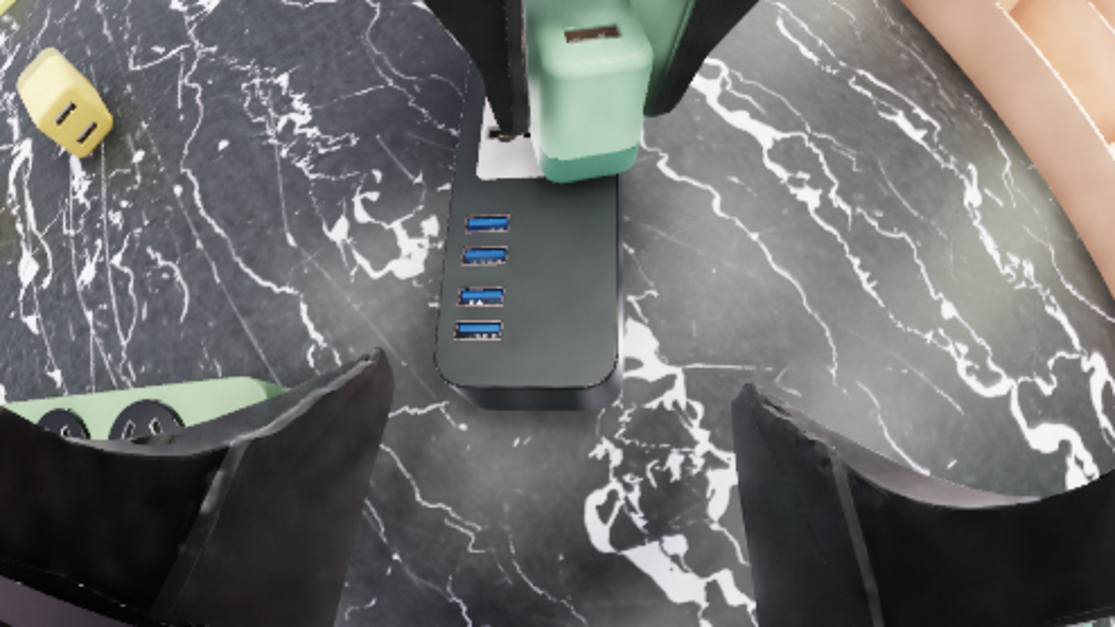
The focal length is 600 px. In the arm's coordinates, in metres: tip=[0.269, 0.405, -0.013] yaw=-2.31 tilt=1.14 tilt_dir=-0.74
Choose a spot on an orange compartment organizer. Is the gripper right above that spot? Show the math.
Orange compartment organizer: at (1073, 48)
Spot straight below the gripper: (564, 379)
Offset right in the picture ≈ 0.222 m
Offset up in the picture ≈ 0.156 m
Picture right, in the arm's axes = (cos(yaw), sin(yaw)) = (cos(-2.31), sin(-2.31)) = (-0.674, -0.739)
Picture up, in the arm's axes = (-sin(yaw), cos(yaw)) = (0.739, -0.674)
Move = offset right × picture right + offset up × picture up = 0.222 × (-0.674, -0.739) + 0.156 × (0.739, -0.674) = (-0.034, -0.269) m
Goal = tip + move = (0.269, 0.405) + (-0.034, -0.269) = (0.235, 0.136) m
Distance to move = √((-0.034)² + (-0.269)²) = 0.271 m
Lined up (within 0.02 m)? 0.271 ≥ 0.02, so no
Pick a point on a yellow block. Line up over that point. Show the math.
Yellow block: at (41, 84)
Spot straight below the gripper: (564, 379)
Offset right in the picture ≈ -0.237 m
Offset up in the picture ≈ 0.117 m
Picture right, in the arm's axes = (cos(yaw), sin(yaw)) = (cos(-2.31), sin(-2.31)) = (-0.674, -0.739)
Picture up, in the arm's axes = (-sin(yaw), cos(yaw)) = (0.739, -0.674)
Move = offset right × picture right + offset up × picture up = -0.237 × (-0.674, -0.739) + 0.117 × (0.739, -0.674) = (0.246, 0.096) m
Goal = tip + move = (0.269, 0.405) + (0.246, 0.096) = (0.515, 0.501) m
Distance to move = √(0.246² + 0.096²) = 0.264 m
Lined up before the move (within 0.02 m)? 0.264 ≥ 0.02, so no
